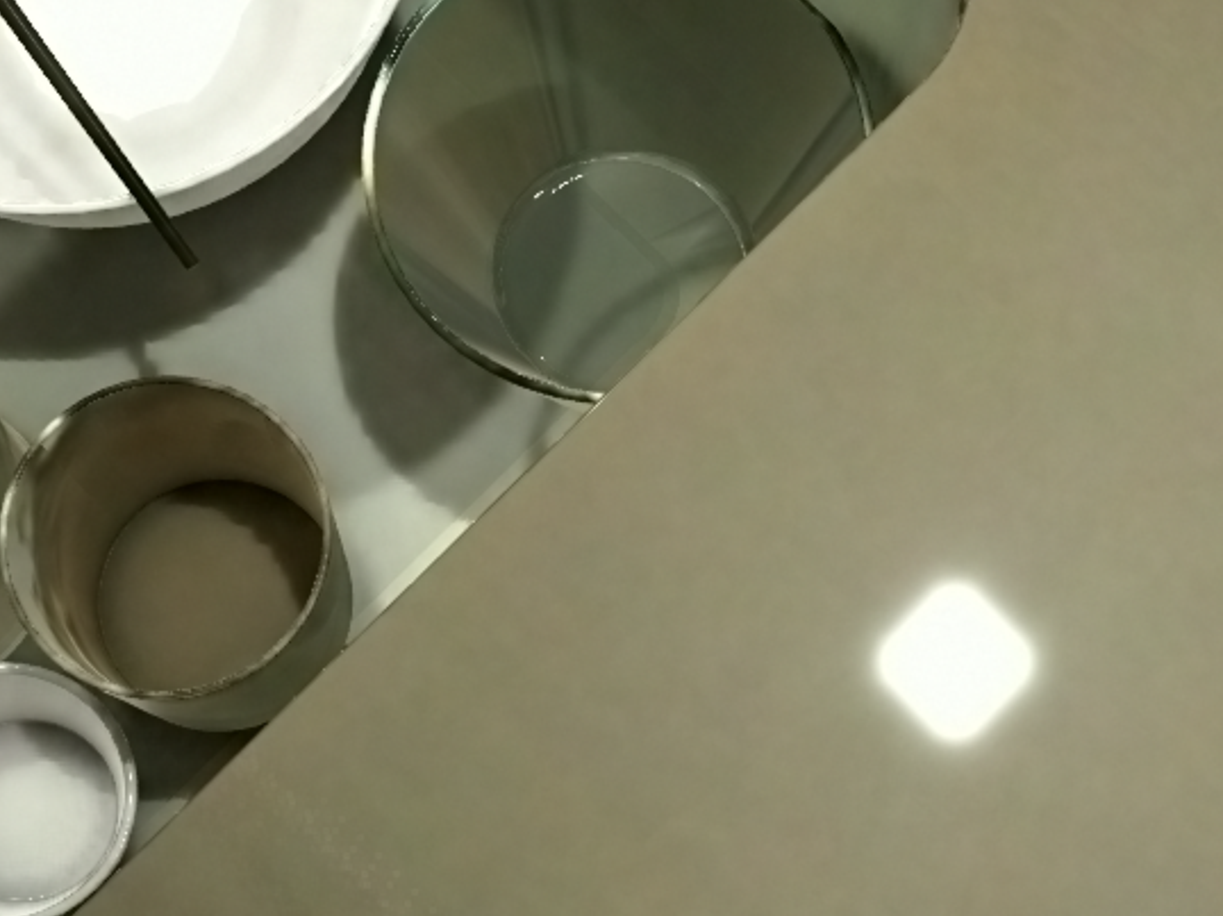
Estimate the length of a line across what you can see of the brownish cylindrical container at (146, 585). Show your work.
Actual size ≈ 7.3 cm
Edges: (63, 669), (297, 435)
Size in pixels = √((297 - 63)² + (669 - 435)²) = 331 px
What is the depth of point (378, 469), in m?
0.738
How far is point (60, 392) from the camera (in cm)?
73.7
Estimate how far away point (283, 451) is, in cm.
67.3
